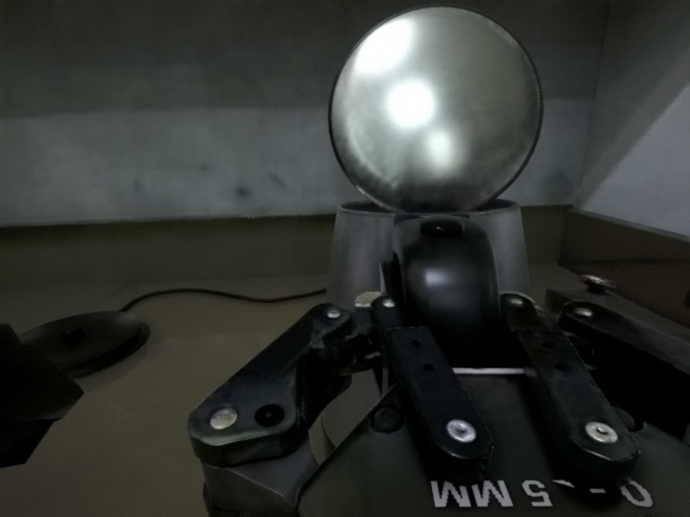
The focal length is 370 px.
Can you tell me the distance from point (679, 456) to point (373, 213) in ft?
0.451

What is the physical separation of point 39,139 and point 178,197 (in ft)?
0.700

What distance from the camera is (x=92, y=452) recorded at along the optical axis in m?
0.283

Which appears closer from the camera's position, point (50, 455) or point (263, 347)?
point (50, 455)

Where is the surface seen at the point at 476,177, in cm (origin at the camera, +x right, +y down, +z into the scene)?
(6.0, -3.7, 17.0)

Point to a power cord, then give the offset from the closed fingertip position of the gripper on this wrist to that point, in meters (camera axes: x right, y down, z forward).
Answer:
(161, 291), offset (-0.322, 0.043, 0.410)

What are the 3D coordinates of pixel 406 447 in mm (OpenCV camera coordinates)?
(12, 37, 73)

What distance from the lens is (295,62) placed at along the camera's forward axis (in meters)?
0.560

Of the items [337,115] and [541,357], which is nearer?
[541,357]

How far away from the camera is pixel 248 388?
0.281ft

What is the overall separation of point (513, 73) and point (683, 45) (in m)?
0.480

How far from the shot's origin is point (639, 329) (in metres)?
0.105

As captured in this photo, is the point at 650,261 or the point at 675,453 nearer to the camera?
the point at 675,453

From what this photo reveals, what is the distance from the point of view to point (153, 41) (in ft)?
1.760

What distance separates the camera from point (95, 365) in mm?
378

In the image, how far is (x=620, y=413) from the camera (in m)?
0.081

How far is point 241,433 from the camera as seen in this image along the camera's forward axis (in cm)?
7.4

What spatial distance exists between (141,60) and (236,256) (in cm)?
31.9
